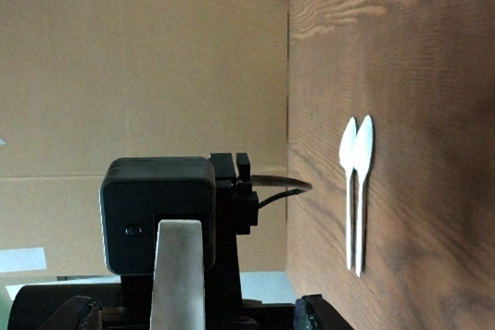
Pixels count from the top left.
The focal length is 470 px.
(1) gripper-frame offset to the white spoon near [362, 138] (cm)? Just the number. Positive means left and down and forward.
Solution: -16.3, 12.1, 35.0
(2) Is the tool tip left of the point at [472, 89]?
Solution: Yep.
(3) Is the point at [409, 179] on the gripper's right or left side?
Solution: right
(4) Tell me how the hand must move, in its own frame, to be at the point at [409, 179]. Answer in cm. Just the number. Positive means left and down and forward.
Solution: -17.4, 11.7, 26.3
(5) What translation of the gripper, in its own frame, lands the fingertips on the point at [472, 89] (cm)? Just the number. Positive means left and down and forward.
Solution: -17.2, 2.3, 21.0
